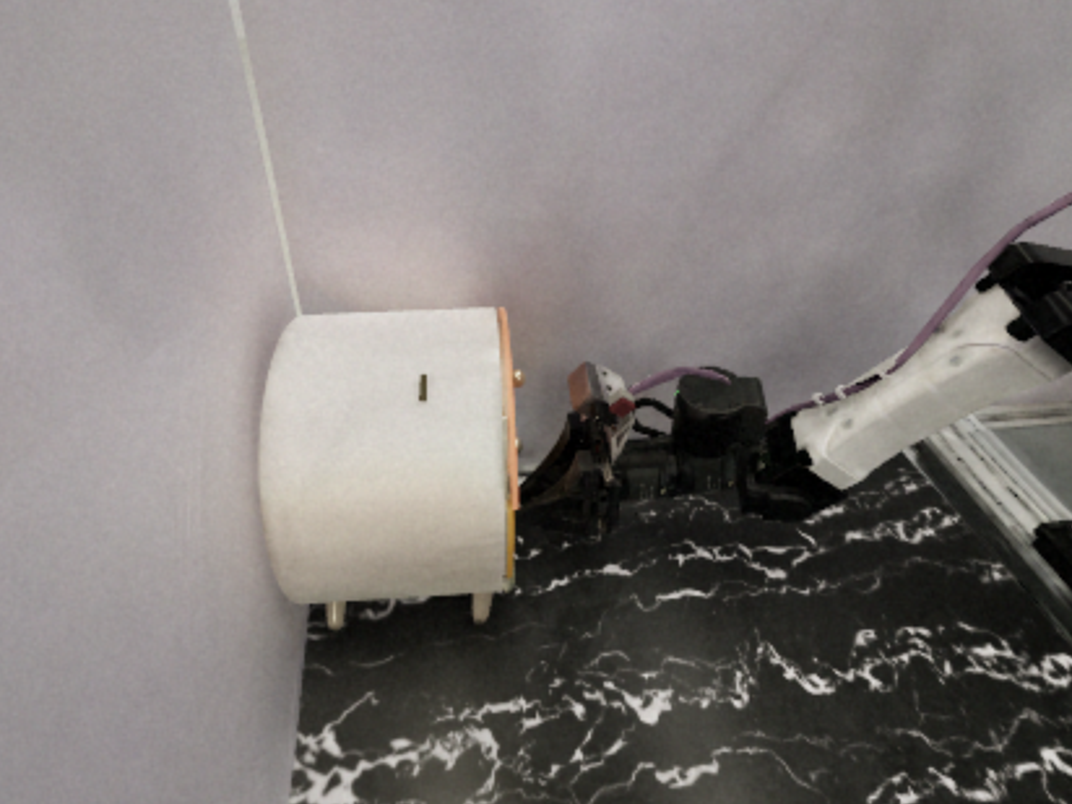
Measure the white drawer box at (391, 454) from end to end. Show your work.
Real size ≈ 22.3 cm
Edge pixels: (387, 312), (397, 598)
Apparent size = √((397 - 387)² + (598 - 312)²) = 286 px
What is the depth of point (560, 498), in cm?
53.3
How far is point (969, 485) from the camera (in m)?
0.715
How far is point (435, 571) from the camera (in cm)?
45.3
